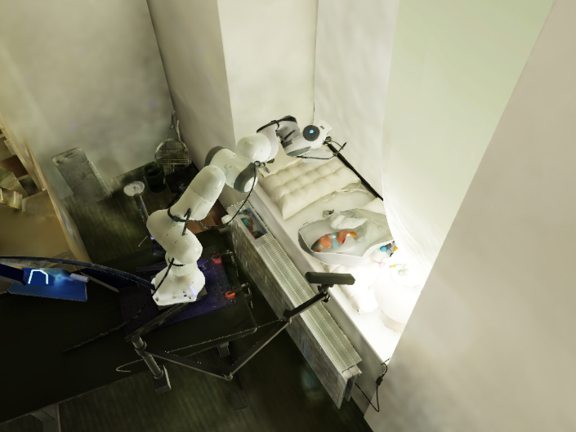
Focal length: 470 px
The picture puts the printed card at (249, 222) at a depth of 2.5 m.
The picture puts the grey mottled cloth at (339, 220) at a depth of 2.1 m.
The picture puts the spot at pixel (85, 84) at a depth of 2.8 m.
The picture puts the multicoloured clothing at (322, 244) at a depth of 2.0 m.
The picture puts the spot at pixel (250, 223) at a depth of 2.5 m.
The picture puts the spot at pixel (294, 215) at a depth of 2.3 m.
